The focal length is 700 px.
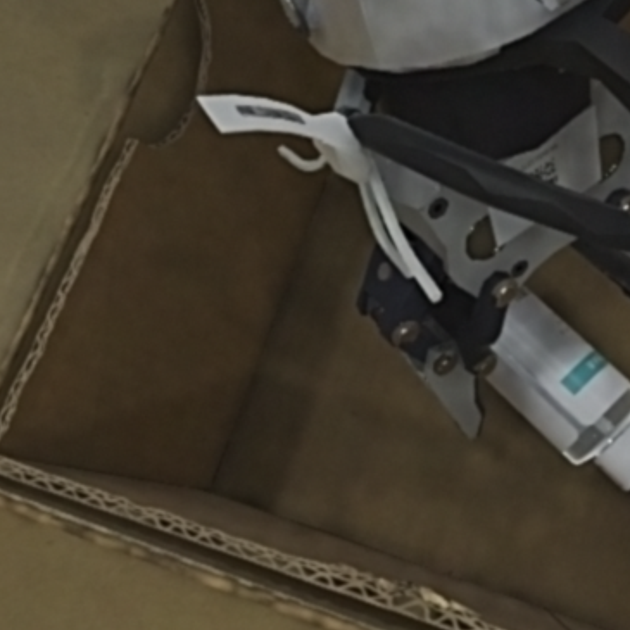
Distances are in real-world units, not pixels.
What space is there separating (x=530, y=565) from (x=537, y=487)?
0.032m

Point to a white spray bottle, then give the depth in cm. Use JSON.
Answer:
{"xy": [541, 349], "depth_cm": 26.6}

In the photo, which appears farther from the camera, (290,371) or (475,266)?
(290,371)

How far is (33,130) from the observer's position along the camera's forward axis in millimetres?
193

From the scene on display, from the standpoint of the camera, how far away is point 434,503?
29.5 cm

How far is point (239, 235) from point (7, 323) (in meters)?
0.108

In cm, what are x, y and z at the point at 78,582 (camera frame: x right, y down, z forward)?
(-4.8, 5.5, 14.8)

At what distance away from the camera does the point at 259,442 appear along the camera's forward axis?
320 millimetres

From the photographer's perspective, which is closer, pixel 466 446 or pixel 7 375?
pixel 7 375

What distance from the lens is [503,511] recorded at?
0.288m

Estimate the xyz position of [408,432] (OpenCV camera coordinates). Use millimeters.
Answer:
(42, 53, 307)

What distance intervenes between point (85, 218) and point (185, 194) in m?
0.041

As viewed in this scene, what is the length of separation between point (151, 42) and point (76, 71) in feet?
0.071

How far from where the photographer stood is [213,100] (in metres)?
0.108

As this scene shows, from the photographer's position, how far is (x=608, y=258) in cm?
25.3

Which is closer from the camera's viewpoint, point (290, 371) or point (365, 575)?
point (365, 575)

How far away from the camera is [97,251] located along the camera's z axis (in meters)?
0.194

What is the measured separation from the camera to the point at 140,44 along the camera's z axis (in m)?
0.202
